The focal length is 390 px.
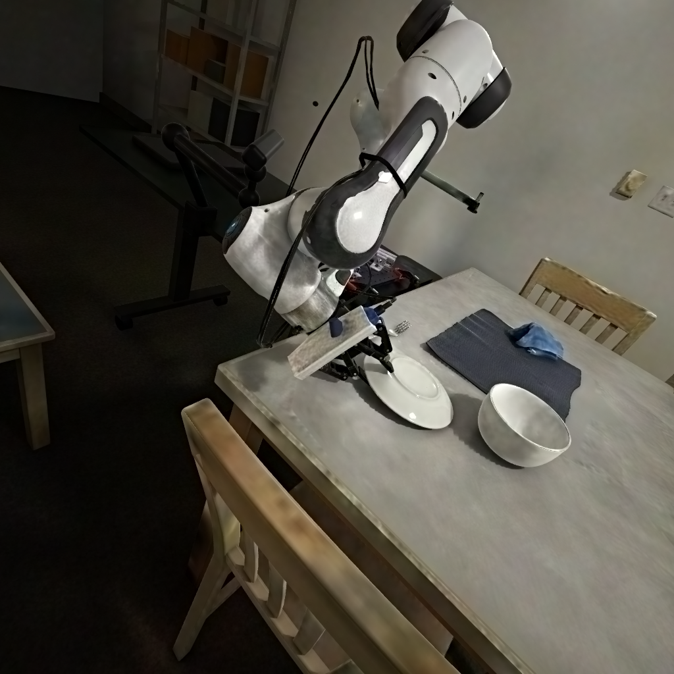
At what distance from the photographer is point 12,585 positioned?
0.914 m

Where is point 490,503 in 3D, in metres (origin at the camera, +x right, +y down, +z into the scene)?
(0.234, 0.254, 0.598)

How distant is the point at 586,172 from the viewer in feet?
6.270

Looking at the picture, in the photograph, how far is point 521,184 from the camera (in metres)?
2.090

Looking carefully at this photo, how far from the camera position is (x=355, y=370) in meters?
0.673

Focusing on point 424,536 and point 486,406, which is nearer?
point 424,536

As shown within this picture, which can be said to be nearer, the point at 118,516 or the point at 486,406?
the point at 486,406

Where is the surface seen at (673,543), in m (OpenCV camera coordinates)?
(0.577, 0.353, 0.670)

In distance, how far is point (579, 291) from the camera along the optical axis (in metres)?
1.453

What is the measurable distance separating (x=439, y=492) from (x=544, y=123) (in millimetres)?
2090

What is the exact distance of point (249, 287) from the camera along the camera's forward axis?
2.308 m

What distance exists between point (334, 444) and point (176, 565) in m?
0.790

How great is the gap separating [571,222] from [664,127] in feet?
1.627

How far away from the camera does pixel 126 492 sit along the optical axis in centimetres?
116.3

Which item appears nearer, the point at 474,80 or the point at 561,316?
the point at 474,80

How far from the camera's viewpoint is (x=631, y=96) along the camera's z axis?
1.742 metres

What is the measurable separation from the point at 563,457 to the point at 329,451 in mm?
489
